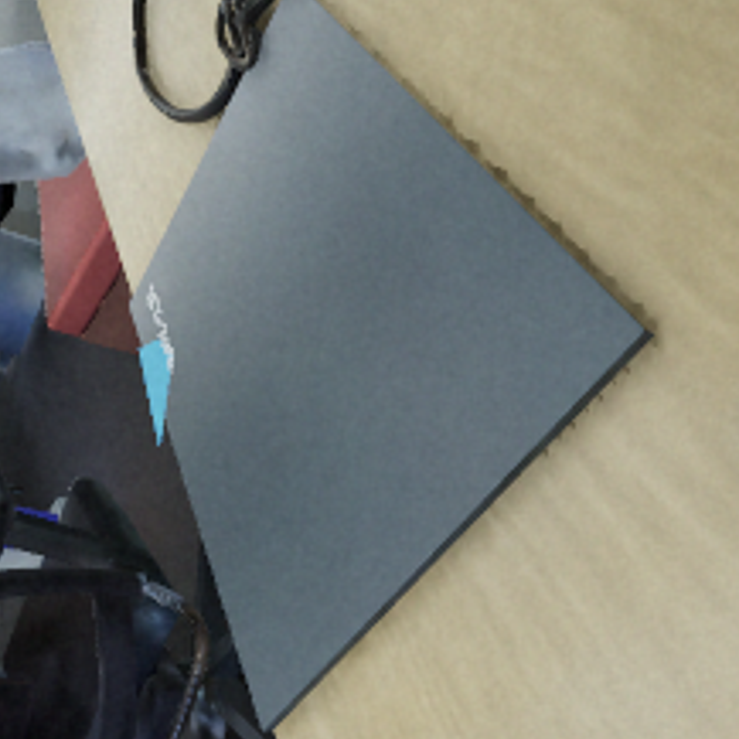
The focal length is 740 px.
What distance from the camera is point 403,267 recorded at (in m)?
0.205

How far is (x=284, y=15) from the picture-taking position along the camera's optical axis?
0.955 feet

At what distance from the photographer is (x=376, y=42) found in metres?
0.249

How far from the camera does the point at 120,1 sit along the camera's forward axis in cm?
46.8

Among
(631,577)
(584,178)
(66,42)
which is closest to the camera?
(631,577)

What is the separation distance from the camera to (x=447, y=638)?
0.168 meters

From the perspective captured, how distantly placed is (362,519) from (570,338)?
7.2cm

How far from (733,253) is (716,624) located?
67 mm

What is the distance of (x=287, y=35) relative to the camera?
11.24 inches

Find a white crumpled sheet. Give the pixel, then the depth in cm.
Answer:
(5, 114), 88.8 cm

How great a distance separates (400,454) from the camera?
7.42 inches

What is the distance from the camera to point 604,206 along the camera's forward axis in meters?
0.167

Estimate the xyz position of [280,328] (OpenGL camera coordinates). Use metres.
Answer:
(-0.029, 0.012, -0.245)

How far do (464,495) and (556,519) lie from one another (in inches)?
0.89

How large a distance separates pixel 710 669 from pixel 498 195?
0.373ft

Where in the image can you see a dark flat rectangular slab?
(393, 362)

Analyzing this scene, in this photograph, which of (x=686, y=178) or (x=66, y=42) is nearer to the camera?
(x=686, y=178)

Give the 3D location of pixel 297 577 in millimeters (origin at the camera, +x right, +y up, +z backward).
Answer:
(-21, -61, -208)

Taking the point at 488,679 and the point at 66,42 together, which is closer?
the point at 488,679
